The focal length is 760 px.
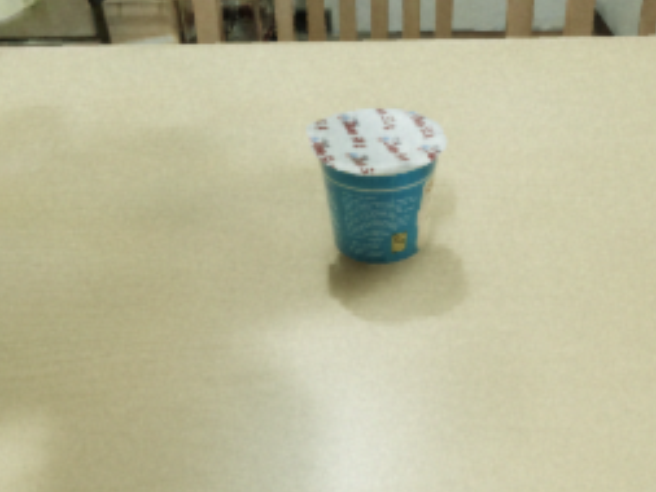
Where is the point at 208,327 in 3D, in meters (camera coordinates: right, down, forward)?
(-0.079, 0.055, 0.508)

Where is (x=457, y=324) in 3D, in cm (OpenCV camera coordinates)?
(8.6, 5.3, 49.4)

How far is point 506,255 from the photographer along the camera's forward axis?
1.815ft

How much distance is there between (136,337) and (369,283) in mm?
163

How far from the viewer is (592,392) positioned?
0.438 m

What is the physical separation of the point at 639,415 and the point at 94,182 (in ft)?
1.587

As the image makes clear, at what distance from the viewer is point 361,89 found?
2.641 feet

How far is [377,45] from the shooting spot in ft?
2.965

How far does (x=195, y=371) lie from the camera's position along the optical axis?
0.474 metres

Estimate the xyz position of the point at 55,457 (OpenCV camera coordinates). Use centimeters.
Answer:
(-15.2, 11.9, 42.5)

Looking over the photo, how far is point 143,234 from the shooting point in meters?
0.604

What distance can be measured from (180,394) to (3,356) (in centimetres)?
12.8

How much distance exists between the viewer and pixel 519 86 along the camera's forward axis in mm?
790

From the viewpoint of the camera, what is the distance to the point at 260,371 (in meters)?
0.470

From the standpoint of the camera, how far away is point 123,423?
17.43 inches

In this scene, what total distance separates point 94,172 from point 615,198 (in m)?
0.451

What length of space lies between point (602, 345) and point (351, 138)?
0.223 meters
